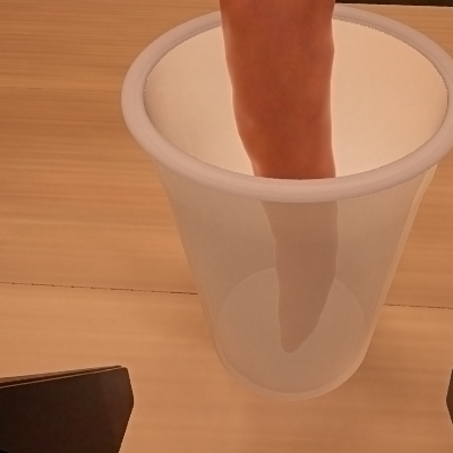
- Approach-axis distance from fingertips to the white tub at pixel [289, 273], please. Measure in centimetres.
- 2.5cm.
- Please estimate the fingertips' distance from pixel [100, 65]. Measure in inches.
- 12.5in.
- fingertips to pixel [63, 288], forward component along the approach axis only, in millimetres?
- 106mm.
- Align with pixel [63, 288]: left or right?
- Left.
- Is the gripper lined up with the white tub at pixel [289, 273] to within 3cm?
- Yep.
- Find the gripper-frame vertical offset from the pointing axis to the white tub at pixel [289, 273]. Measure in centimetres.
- Up: 1.3cm.
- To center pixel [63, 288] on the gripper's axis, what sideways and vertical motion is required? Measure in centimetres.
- Left: 10.2cm; down: 5.3cm.
